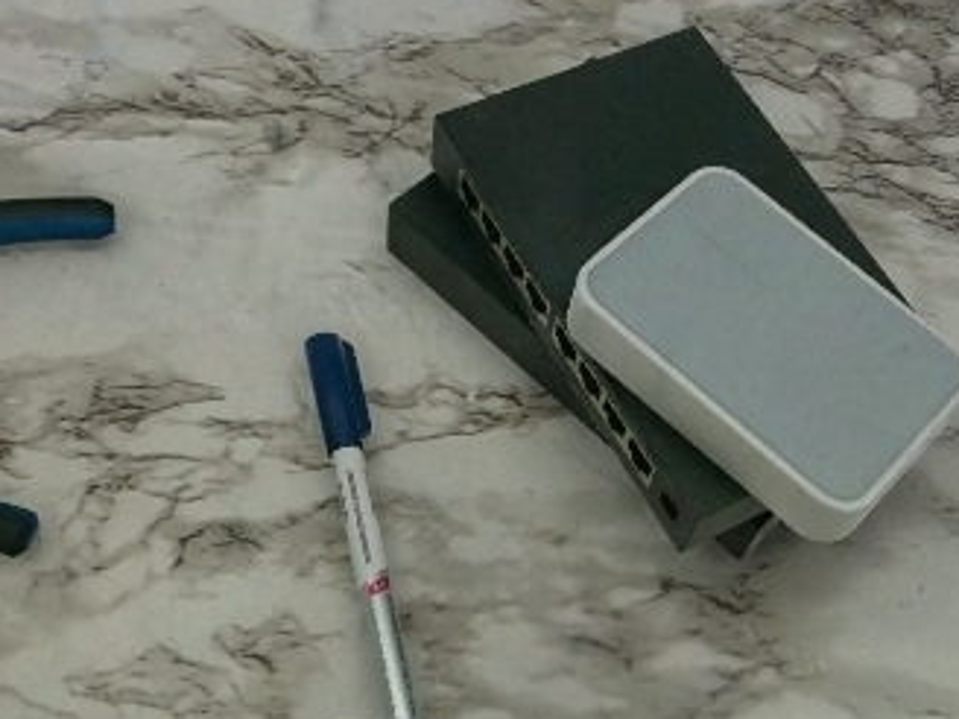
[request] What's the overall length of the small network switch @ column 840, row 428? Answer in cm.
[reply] 10.4 cm
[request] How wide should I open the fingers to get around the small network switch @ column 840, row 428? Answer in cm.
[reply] 7.2 cm
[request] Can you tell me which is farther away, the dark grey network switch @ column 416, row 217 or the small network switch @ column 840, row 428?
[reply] the dark grey network switch
